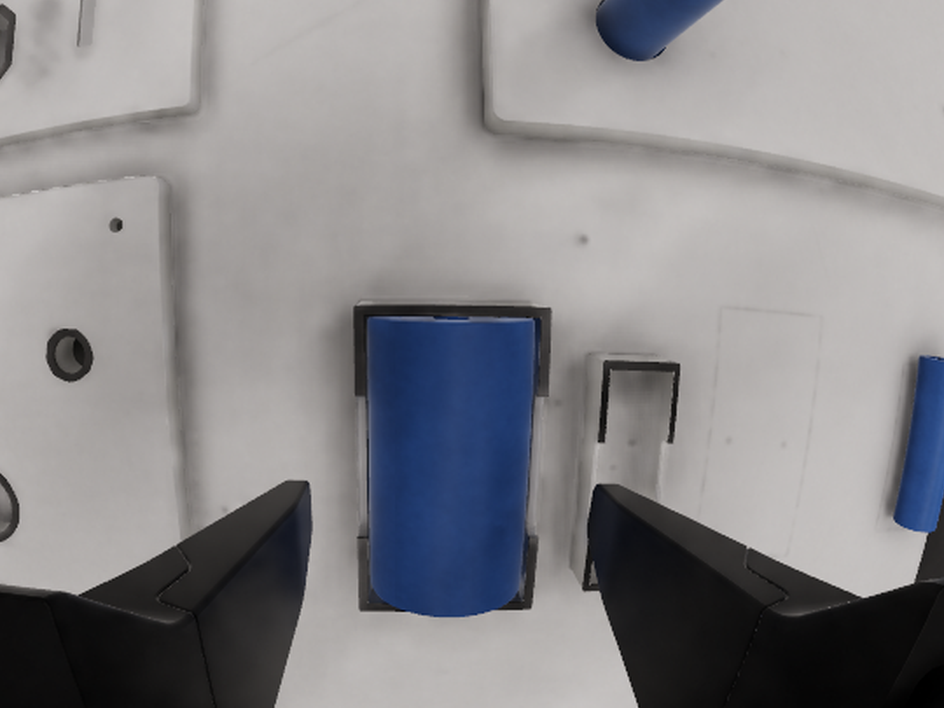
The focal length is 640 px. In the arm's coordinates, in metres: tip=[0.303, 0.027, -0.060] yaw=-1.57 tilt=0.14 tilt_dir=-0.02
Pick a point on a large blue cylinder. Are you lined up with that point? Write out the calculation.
Large blue cylinder: pixel (450, 430)
Going straight down, the gripper lands at: (450, 501)
Offset right in the picture ≈ 0.000 m
Offset up in the picture ≈ 0.014 m
Picture right, in the arm's axes = (cos(yaw), sin(yaw)) = (cos(-1.57), sin(-1.57)) = (0.001, -1.000)
Picture up, in the arm's axes = (-sin(yaw), cos(yaw)) = (1.000, 0.001)
Move = offset right × picture right + offset up × picture up = 0.000 × (0.001, -1.000) + 0.014 × (1.000, 0.001) = (0.014, 0.000) m
New position = tip + move = (0.303, 0.027) + (0.014, 0.000) = (0.317, 0.027) m
Length of the move = √(0.014² + 0.000²) = 0.014 m
Lined up (within 0.02 m)? 0.014 < 0.02, so yes
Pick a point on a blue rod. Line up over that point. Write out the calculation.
Blue rod: pixel (918, 497)
Going straight down, the gripper lands at: (450, 501)
Offset right in the picture ≈ 0.140 m
Offset up in the picture ≈ -0.008 m
Picture right, in the arm's axes = (cos(yaw), sin(yaw)) = (cos(-1.57), sin(-1.57)) = (0.001, -1.000)
Picture up, in the arm's axes = (-sin(yaw), cos(yaw)) = (1.000, 0.001)
Move = offset right × picture right + offset up × picture up = 0.140 × (0.001, -1.000) + (-0.008) × (1.000, 0.001) = (-0.008, -0.140) m
New position = tip + move = (0.303, 0.027) + (-0.008, -0.140) = (0.295, -0.113) m
Length of the move = √((-0.008)² + (-0.140)²) = 0.140 m
Already lined up (within 0.02 m)? 0.140 ≥ 0.02, so no
